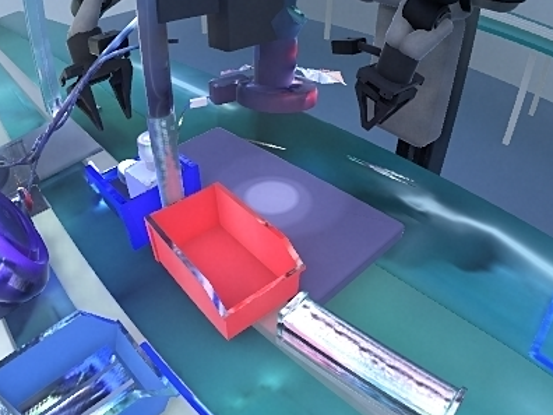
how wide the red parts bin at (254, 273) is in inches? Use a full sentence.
For the red parts bin at (254, 273), the width is 4.7 inches.
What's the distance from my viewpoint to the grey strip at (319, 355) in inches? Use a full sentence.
The grey strip at (319, 355) is at a depth of 14.1 inches.
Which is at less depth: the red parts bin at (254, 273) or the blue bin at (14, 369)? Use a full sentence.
Between the red parts bin at (254, 273) and the blue bin at (14, 369), the one that comes first in depth is the blue bin.
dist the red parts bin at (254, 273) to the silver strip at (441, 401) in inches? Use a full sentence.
The real-world distance between the red parts bin at (254, 273) and the silver strip at (441, 401) is approximately 10.1 inches.
